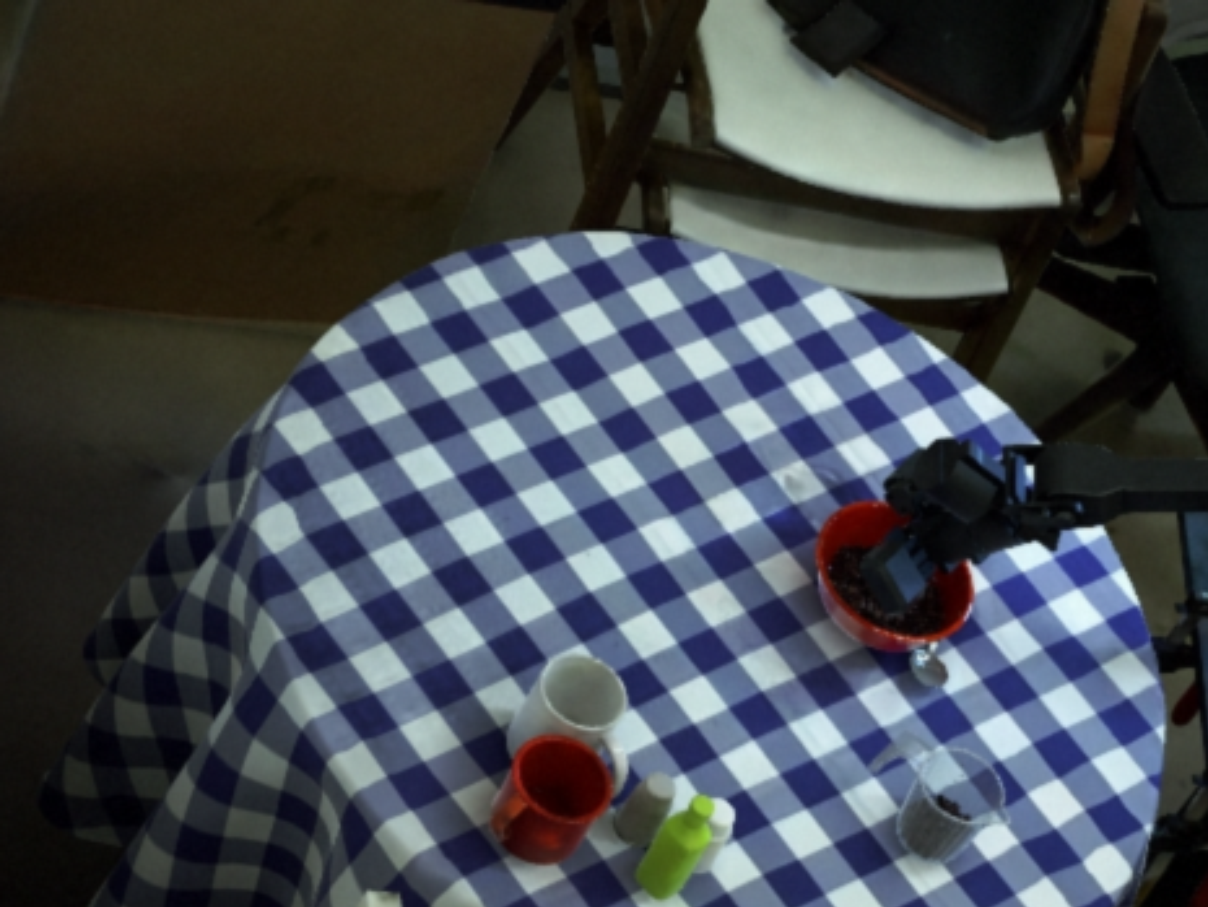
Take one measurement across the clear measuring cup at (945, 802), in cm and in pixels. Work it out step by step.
Actual size ≈ 11.7 cm
Opposite edges: (901, 733), (970, 841)
Size in the image = √((970 − 901)² + (841 − 733)²) = 128 px
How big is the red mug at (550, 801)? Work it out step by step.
Actual size ≈ 11.7 cm
Opposite edges: (521, 860), (581, 740)
Size in the image = √((581 − 521)² + (860 − 740)²) = 134 px
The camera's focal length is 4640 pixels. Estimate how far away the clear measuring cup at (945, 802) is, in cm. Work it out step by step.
Depth = focal length × actual size ÷ size in the image = 4640 × 11.7 ÷ 128 = 424.1 cm
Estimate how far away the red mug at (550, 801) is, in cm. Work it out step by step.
Depth = focal length × actual size ÷ size in the image = 4640 × 11.7 ÷ 134 = 405.1 cm
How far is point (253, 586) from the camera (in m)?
4.195
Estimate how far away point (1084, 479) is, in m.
4.237
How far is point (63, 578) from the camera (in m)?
5.046
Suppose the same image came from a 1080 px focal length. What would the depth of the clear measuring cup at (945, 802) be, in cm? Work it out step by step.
Depth = focal length × actual size ÷ size in the image = 1080 × 11.7 ÷ 128 = 98.7 cm
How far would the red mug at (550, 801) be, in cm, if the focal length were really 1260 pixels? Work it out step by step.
Depth = focal length × actual size ÷ size in the image = 1260 × 11.7 ÷ 134 = 110.0 cm
